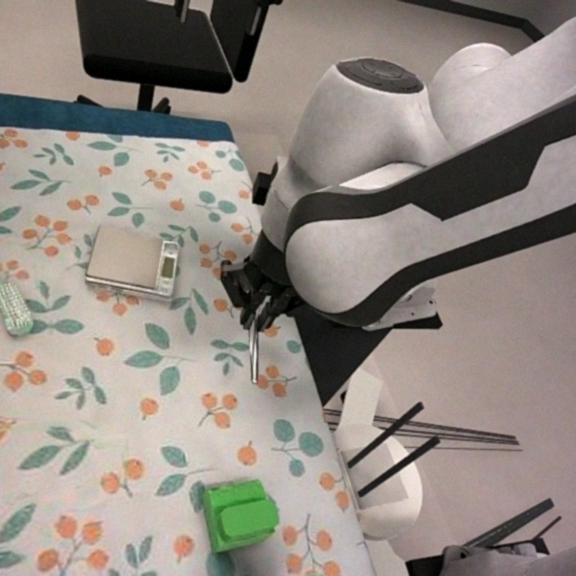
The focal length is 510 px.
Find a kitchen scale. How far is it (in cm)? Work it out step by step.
Location: (116, 262)
Opposite edges: (90, 255), (175, 272)
Size in the image = √((175 − 90)² + (272 − 255)²) = 87 px
Real size ≈ 12.1 cm
Depth = focal length × real size ÷ size in the image = 510 × 12.1 ÷ 87 = 70.9 cm
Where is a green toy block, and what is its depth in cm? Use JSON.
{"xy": [232, 520], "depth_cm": 51.3}
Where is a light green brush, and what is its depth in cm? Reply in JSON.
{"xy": [16, 320], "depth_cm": 61.6}
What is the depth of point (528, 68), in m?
0.510
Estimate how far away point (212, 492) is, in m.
0.547
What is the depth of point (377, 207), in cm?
30.2
